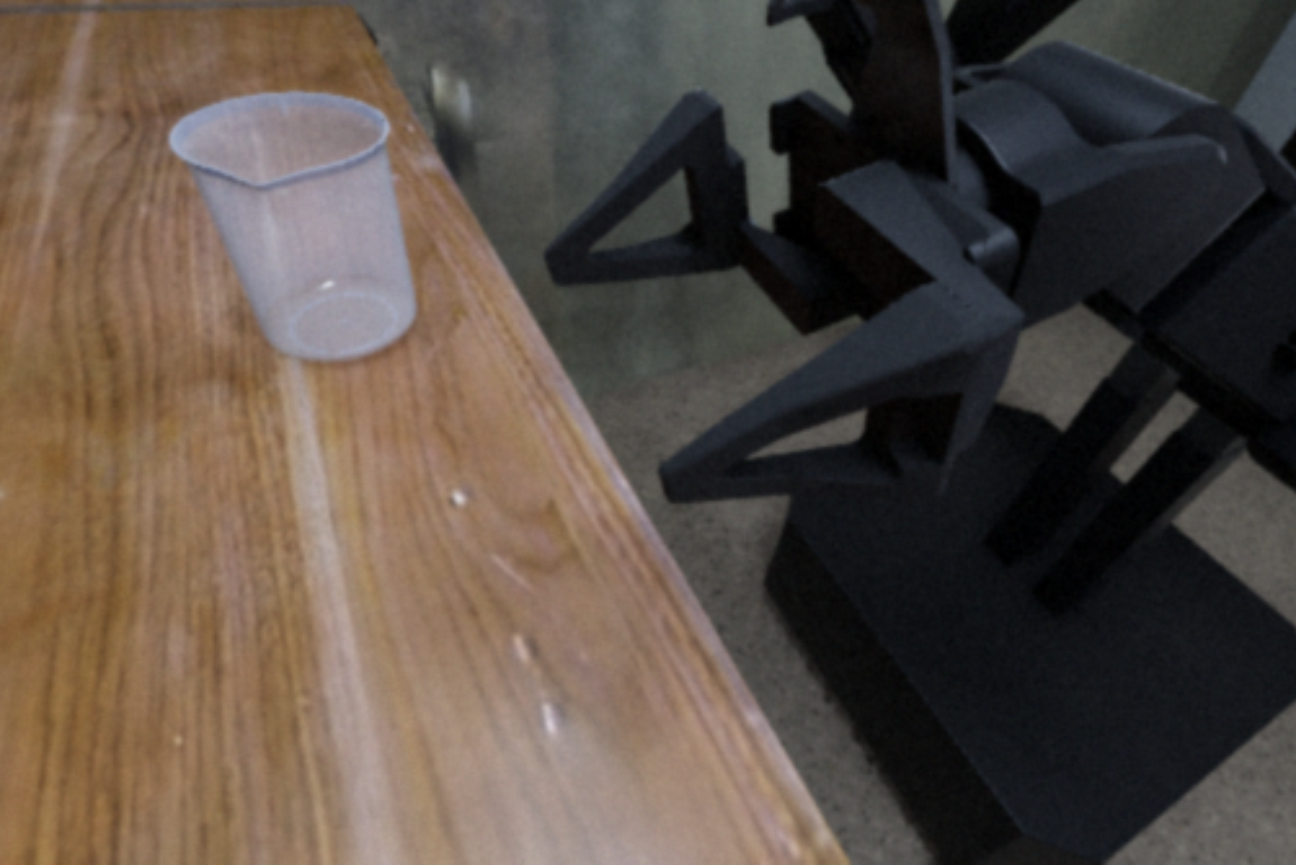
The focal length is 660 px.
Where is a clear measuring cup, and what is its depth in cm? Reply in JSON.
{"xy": [308, 210], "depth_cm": 24.8}
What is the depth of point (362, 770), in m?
0.19
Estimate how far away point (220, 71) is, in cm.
52.9
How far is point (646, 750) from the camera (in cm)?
19.9
